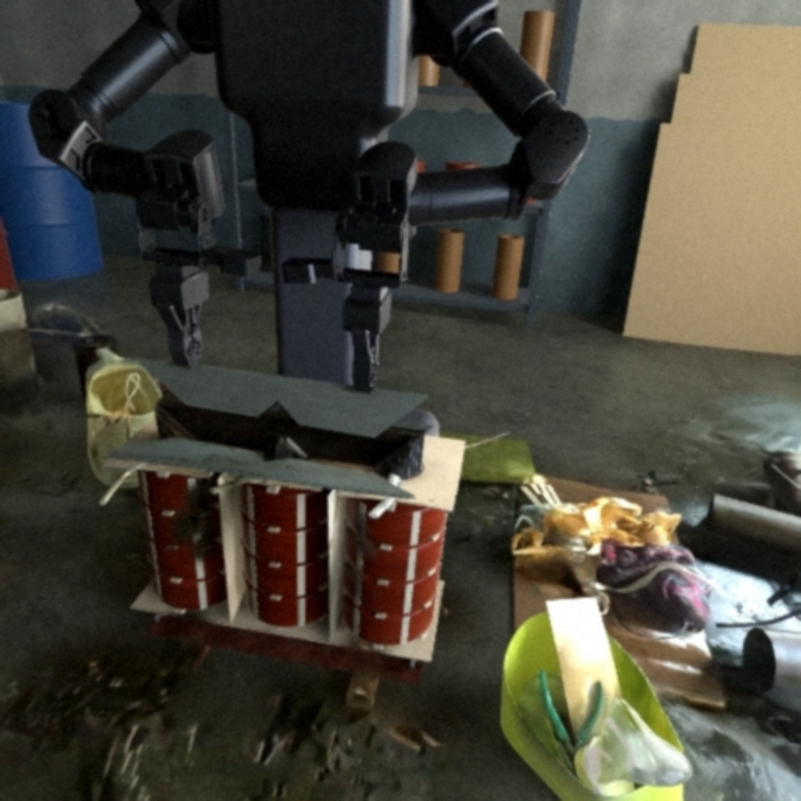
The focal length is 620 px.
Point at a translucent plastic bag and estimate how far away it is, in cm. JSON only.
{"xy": [665, 767], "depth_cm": 90.0}
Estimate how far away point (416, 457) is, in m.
1.024
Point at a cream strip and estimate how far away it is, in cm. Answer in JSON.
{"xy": [573, 639], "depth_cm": 114.9}
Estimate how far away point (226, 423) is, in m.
1.067
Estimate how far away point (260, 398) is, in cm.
99.7
